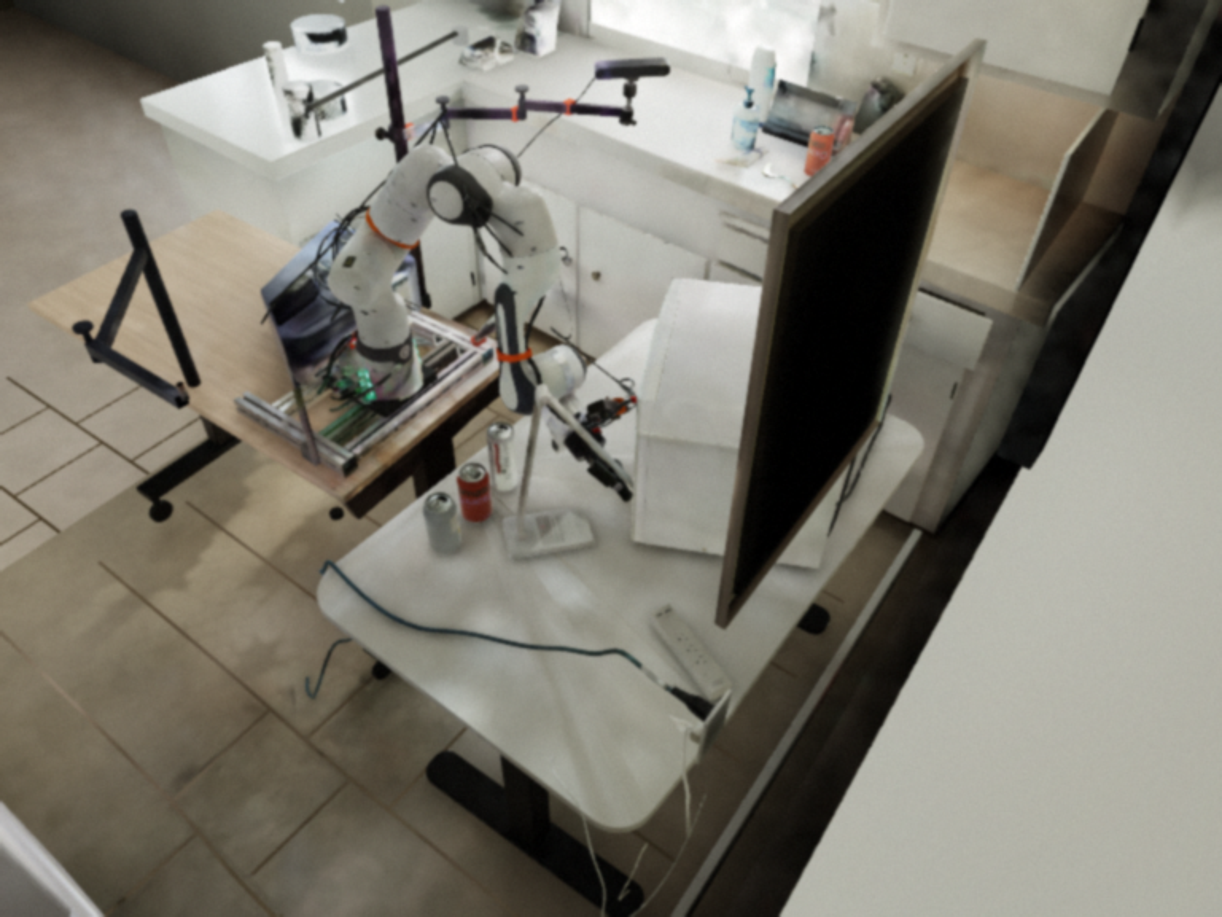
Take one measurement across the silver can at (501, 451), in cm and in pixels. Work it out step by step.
Actual span ≈ 15.6 cm
Endpoints: (499, 421), (504, 491)
Span in the image = √((504 − 499)² + (491 − 421)²) = 70 px
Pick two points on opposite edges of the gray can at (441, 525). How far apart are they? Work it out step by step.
Actual span ≈ 12.5 cm
Endpoints: (436, 492), (446, 552)
Span in the image = √((446 − 436)² + (552 − 492)²) = 61 px
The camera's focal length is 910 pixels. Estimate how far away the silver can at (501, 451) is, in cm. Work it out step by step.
Depth = focal length × actual span / span in the image = 910 × 15.6 / 70 = 202.8 cm
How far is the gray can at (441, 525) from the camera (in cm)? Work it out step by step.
Depth = focal length × actual span / span in the image = 910 × 12.5 / 61 = 186.5 cm
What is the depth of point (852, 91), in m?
2.77
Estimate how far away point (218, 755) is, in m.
2.31
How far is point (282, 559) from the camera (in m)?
2.77
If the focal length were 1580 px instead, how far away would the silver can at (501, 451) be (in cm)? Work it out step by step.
Depth = focal length × actual span / span in the image = 1580 × 15.6 / 70 = 352.1 cm
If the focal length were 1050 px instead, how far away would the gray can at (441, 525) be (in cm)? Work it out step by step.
Depth = focal length × actual span / span in the image = 1050 × 12.5 / 61 = 215.2 cm
